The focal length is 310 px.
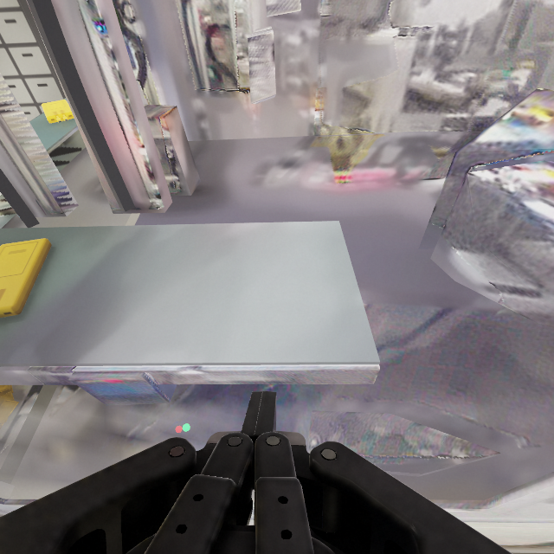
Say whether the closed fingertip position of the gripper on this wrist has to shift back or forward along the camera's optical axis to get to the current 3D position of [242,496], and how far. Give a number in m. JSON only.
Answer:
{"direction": "back", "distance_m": 0.048}

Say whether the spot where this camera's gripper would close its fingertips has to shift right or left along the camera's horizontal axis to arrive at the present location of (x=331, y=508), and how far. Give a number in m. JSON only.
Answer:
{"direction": "right", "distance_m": 0.023}

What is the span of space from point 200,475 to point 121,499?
0.075ft

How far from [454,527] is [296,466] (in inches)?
1.80

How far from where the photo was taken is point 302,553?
6.3cm

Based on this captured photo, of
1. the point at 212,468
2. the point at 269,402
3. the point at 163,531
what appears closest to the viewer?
the point at 163,531

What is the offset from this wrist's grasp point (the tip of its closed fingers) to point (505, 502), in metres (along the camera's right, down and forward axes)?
(0.237, 0.163, 0.166)

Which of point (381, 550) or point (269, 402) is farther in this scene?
point (269, 402)

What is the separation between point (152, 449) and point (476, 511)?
1.399ft

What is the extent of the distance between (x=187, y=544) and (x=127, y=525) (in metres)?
0.046

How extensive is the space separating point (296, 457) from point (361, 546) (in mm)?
29

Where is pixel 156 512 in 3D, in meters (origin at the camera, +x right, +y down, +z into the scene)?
(-0.040, 0.077, 0.103)

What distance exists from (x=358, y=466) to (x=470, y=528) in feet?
0.096

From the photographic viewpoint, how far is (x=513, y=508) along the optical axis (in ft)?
1.122

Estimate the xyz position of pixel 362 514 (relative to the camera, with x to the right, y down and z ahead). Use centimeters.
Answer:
(2.6, 7.2, 9.5)

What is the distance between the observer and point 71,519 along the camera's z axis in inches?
3.00

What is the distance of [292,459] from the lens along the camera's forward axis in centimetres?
9.7

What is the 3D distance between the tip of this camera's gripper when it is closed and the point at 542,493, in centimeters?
31.0

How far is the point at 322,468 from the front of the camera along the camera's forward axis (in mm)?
94

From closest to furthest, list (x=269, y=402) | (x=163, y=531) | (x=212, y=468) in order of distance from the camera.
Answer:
(x=163, y=531)
(x=212, y=468)
(x=269, y=402)

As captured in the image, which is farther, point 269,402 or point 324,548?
point 269,402

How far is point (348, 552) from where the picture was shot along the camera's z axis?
9.1 cm

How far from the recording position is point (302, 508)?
7.4cm

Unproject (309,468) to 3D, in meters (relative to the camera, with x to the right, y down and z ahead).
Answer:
(0.010, 0.061, 0.099)

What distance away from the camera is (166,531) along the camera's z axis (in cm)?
6.7

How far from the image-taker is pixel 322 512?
0.313ft

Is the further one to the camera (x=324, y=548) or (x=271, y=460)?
(x=271, y=460)
